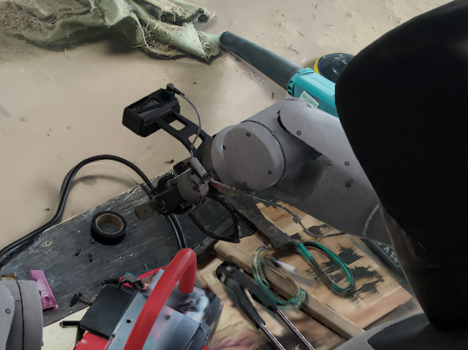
Prompt: How much distance lies between the wood handled hammer at (317, 310) and the black power cord at (27, 236), point to point?
[A] 39 cm
[B] 84 cm
[C] 18 cm
Response: A

Prompt: Can you tell whether the black tape roll at (97, 219) is broader than 3 cm?
[A] Yes
[B] No
Response: A

